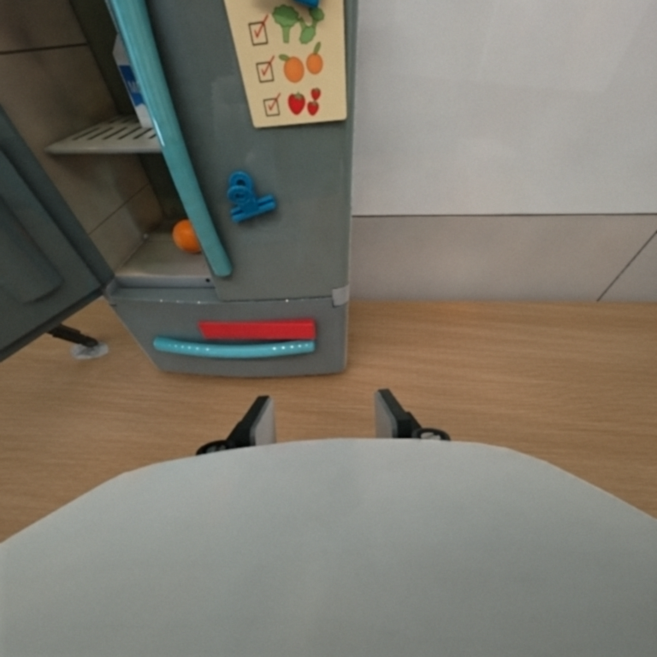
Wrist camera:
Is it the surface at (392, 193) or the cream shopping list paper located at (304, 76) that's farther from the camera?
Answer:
The surface at (392, 193) is deeper.
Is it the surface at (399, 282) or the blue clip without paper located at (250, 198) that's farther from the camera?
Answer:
The surface at (399, 282) is deeper.
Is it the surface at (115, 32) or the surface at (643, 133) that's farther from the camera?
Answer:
The surface at (643, 133) is deeper.
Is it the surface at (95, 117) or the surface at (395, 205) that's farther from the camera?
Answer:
The surface at (395, 205) is deeper.
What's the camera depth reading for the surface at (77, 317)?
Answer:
It's about 27.5 inches away.
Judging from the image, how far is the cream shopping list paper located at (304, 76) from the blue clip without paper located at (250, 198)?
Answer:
Roughly 4.3 inches.
